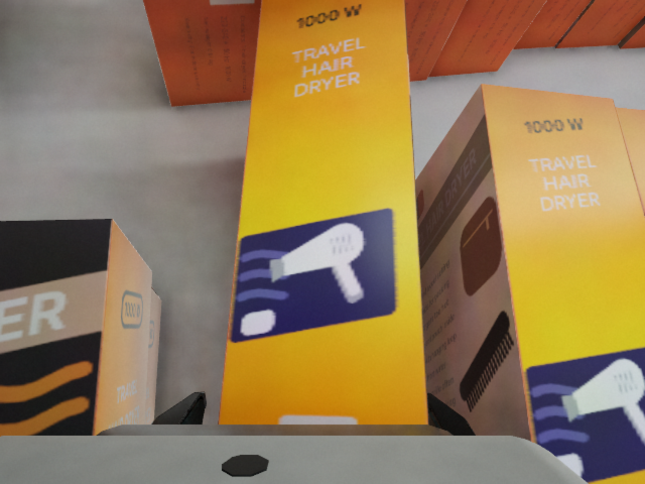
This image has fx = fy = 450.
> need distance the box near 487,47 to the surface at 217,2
17.9 cm.
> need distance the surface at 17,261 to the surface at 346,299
9.3 cm.
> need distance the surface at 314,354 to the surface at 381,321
2.0 cm.
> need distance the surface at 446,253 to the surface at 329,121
7.9 cm.
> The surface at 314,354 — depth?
12.1 cm.
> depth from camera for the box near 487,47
29.6 cm.
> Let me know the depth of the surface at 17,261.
12.7 cm.
